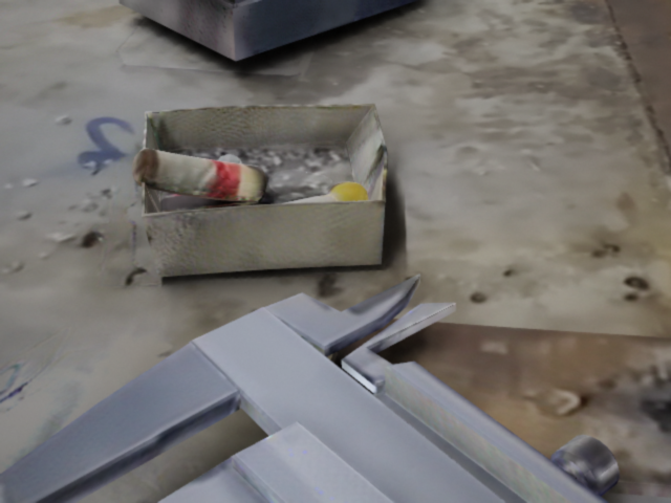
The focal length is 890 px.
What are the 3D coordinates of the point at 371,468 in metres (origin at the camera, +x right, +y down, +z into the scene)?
(0.004, 0.026, 0.108)

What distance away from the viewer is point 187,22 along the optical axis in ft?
0.876

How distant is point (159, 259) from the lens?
0.174 meters

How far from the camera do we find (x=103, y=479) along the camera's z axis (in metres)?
0.111

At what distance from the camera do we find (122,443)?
113mm

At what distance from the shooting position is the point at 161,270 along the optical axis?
17.7 centimetres

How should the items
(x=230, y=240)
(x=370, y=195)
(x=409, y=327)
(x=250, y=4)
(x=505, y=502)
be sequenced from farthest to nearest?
(x=250, y=4) > (x=370, y=195) > (x=230, y=240) > (x=409, y=327) > (x=505, y=502)

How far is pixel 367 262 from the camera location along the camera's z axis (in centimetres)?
17.9

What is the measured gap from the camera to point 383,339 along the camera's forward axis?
0.132m

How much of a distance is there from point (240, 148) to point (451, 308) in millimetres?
94

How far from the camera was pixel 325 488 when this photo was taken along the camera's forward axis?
0.337ft

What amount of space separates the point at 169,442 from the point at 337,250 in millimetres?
69

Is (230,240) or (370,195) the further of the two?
(370,195)

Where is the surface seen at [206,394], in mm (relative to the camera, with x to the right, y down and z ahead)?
(-17, 19, 121)

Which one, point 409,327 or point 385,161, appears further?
point 385,161

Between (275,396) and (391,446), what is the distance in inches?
0.71
